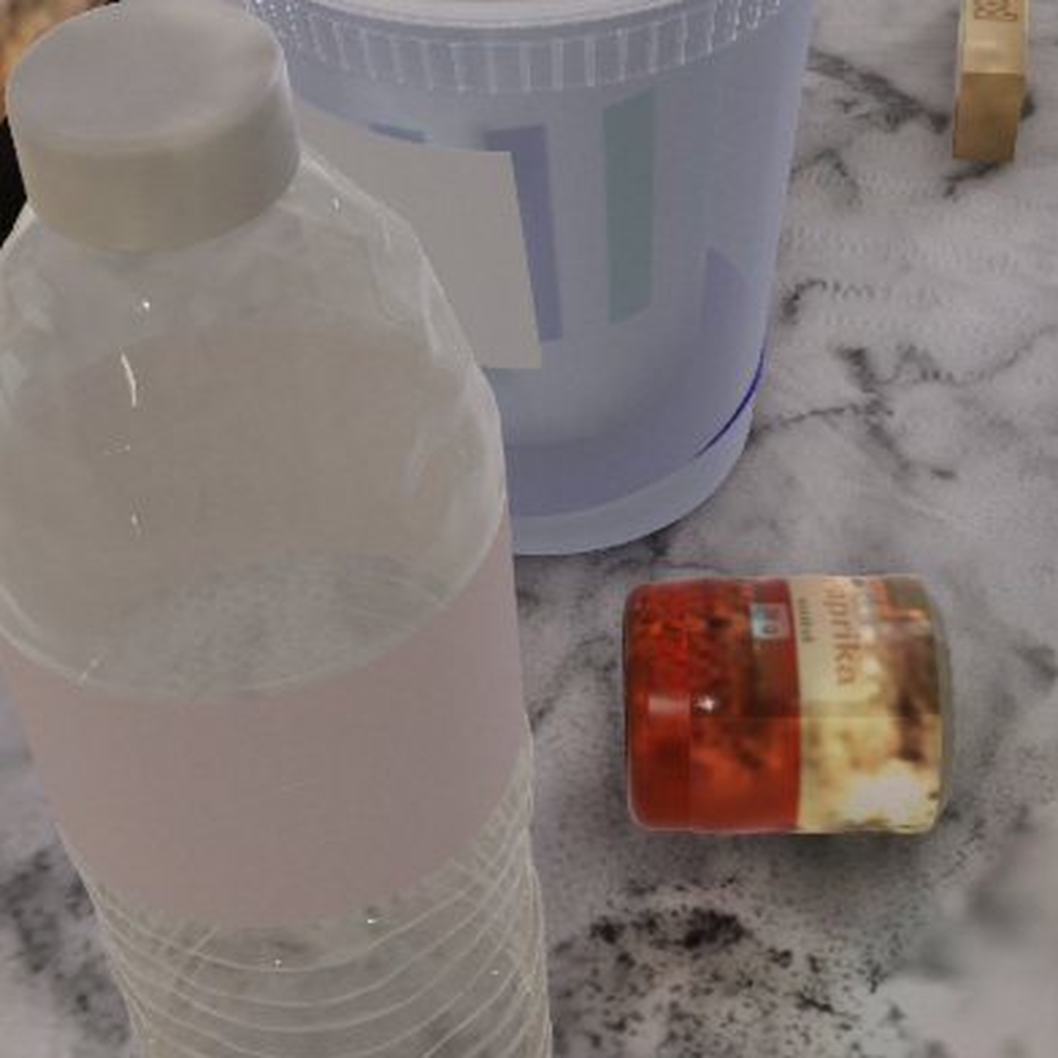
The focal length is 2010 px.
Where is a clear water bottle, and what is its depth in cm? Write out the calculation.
Pixel: (345, 780)
Opposite edges: (14, 702), (518, 653)
Size in pixels = √((518 - 14)² + (702 - 653)²) = 506 px
Physical size ≈ 6.0 cm
Distance from the camera = focal length · physical size / size in pixels = 2010 · 6.0 / 506 = 23.8 cm
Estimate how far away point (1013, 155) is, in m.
0.491
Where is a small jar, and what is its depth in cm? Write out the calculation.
Pixel: (807, 748)
Opposite edges: (690, 706), (952, 702)
Size in pixels = √((952 - 690)² + (706 - 702)²) = 262 px
Physical size ≈ 4.3 cm
Distance from the camera = focal length · physical size / size in pixels = 2010 · 4.3 / 262 = 33.0 cm
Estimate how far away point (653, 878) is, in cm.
35.7
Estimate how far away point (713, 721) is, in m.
0.332
